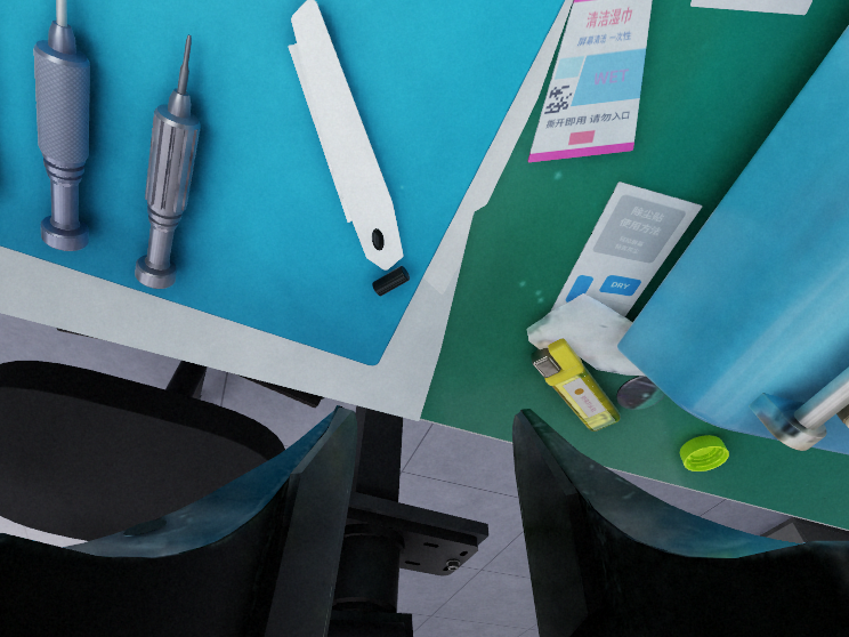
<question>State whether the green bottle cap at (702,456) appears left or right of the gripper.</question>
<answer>Confirmed: right.</answer>
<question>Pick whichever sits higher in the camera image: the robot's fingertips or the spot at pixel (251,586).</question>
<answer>The robot's fingertips are higher in the camera image.</answer>
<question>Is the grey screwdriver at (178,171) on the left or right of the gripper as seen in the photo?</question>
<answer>My answer: left.</answer>
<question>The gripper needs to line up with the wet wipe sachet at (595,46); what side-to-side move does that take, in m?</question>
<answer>For the wet wipe sachet at (595,46): 0.062 meters to the right.</answer>
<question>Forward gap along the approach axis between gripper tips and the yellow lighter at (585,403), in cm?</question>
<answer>Approximately 9.4 centimeters.</answer>
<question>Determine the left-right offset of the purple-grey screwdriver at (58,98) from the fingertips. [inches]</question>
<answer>Maybe 5.4 inches to the left.</answer>
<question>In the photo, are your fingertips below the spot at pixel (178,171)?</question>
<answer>Yes.</answer>
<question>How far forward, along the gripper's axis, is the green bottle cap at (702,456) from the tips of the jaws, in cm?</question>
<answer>9.4 centimeters in the pointing direction.</answer>
